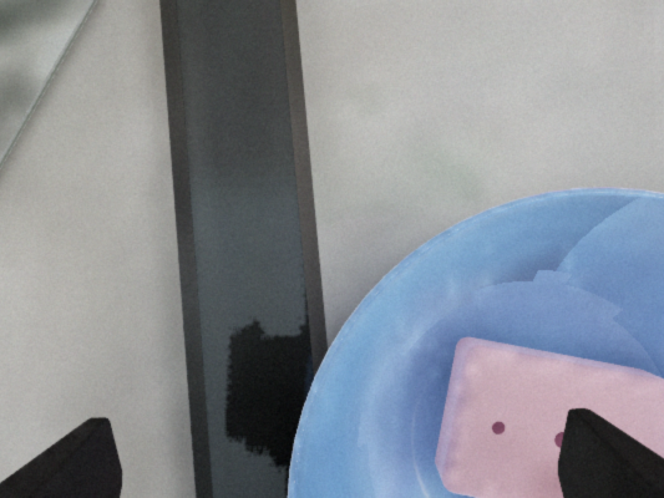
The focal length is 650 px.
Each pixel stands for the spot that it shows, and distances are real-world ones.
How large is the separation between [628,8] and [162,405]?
8.34 inches

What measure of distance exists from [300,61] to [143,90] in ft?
0.181

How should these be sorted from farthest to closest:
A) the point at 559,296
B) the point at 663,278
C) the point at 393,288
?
the point at 559,296, the point at 663,278, the point at 393,288

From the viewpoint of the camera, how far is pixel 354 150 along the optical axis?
22.3 centimetres

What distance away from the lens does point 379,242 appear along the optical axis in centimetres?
22.1

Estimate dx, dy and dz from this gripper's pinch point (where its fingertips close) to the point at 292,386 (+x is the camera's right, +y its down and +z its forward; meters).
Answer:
(-0.015, 0.015, 0.114)

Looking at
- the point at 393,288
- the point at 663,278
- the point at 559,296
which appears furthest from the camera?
the point at 559,296

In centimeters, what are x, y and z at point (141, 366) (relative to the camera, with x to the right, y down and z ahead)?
(-6.5, 4.0, 21.8)

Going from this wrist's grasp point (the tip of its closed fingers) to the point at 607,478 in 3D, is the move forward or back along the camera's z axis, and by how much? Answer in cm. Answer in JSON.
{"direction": "back", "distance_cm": 1.8}

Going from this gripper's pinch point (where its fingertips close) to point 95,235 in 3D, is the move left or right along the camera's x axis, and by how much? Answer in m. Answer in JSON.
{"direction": "left", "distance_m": 0.082}

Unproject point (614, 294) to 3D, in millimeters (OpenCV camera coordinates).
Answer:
(89, 14, 203)

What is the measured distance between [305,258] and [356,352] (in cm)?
5.2

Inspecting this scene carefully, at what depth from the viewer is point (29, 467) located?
84 millimetres

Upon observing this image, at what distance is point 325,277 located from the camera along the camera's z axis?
0.724 ft

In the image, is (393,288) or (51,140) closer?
(393,288)

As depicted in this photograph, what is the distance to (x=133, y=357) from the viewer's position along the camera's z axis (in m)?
0.218

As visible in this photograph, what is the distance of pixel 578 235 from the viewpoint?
0.597ft

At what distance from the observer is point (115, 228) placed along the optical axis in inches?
8.67

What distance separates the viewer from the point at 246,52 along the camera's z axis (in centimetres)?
22.4

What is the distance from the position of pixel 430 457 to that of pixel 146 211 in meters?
0.127

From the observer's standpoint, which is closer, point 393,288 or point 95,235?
point 393,288

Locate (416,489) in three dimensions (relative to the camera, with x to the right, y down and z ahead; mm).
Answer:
(28, 79, 212)

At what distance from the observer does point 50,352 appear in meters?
0.218

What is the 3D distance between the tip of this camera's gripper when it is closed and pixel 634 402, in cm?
12.1

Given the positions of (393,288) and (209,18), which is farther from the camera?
(209,18)

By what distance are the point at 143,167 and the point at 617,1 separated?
6.88 inches

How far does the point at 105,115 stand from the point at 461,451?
6.31 inches
